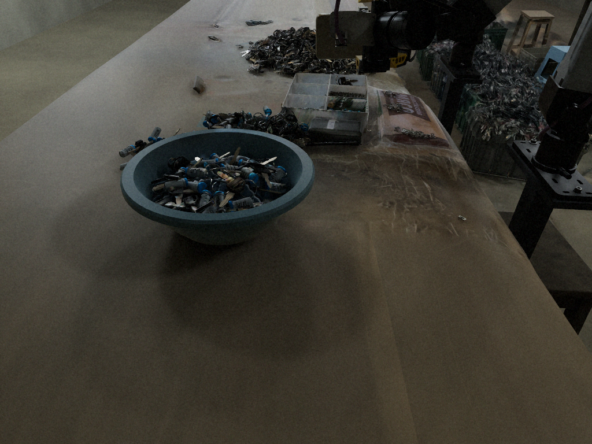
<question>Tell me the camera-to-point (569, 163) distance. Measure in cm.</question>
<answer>69.6</answer>
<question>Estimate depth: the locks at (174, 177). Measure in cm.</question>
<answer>55.5</answer>
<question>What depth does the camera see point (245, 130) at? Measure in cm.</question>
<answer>67.3</answer>
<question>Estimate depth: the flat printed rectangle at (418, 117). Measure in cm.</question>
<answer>93.0</answer>
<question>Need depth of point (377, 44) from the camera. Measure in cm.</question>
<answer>74.3</answer>
